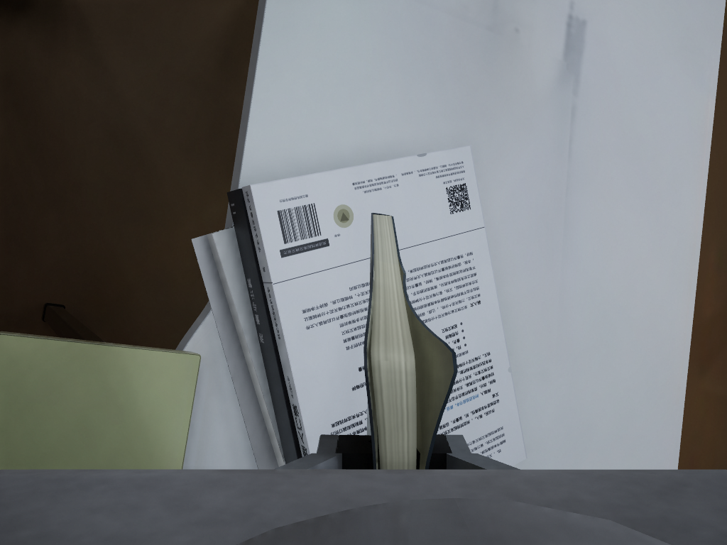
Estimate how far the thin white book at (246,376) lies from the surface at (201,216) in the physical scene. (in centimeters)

Estimated: 75.1 cm.

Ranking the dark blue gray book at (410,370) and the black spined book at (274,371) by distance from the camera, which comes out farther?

The black spined book, by depth.

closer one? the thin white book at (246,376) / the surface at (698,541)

It looks like the surface at (698,541) is nearer.

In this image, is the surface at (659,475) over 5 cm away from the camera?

yes

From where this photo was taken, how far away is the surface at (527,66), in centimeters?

It's 60.8 cm away.

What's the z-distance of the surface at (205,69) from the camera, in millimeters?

It's about 1166 mm away.

